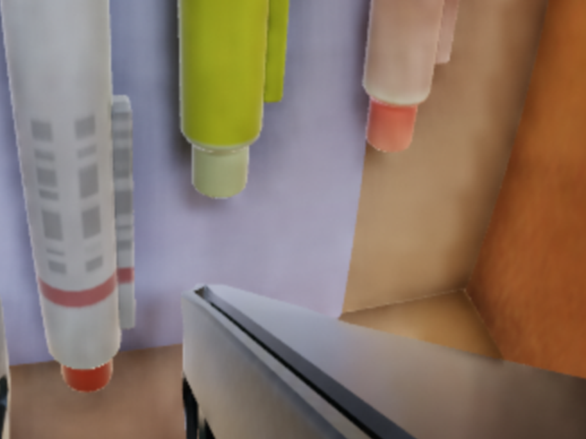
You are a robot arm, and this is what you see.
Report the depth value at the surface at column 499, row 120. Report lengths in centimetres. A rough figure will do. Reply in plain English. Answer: The distance from the camera to the surface at column 499, row 120 is 10 cm.
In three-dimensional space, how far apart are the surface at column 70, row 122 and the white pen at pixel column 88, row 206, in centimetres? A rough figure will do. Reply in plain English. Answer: The distance separating the surface at column 70, row 122 and the white pen at pixel column 88, row 206 is roughly 1 cm.
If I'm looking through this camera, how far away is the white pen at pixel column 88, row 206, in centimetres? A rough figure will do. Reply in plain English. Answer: The z-distance from the camera to the white pen at pixel column 88, row 206 is 7 cm.
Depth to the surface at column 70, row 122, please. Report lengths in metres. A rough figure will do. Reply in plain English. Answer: In this image, the depth of the surface at column 70, row 122 is roughly 0.06 m.
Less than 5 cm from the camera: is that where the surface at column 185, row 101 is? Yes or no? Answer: No.
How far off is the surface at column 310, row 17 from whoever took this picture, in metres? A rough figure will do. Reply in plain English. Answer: The surface at column 310, row 17 lies at roughly 0.08 m from the camera.
